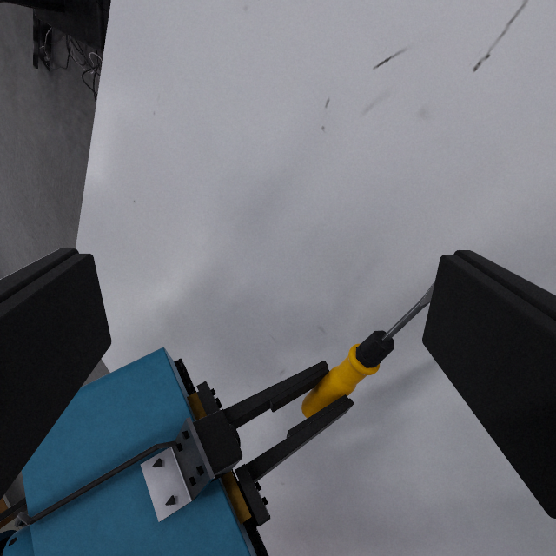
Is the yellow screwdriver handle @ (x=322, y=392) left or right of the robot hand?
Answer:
right
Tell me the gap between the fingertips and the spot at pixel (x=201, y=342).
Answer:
38.9 centimeters
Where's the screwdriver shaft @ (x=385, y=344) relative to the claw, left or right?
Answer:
right
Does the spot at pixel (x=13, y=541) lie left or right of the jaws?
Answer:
left
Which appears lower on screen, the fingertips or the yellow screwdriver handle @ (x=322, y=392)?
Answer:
the yellow screwdriver handle @ (x=322, y=392)
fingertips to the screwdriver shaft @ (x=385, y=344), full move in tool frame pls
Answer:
6.1 centimeters to the right; 6.9 centimeters down; 8.0 centimeters forward
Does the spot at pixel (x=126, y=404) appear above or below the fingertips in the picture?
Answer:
below
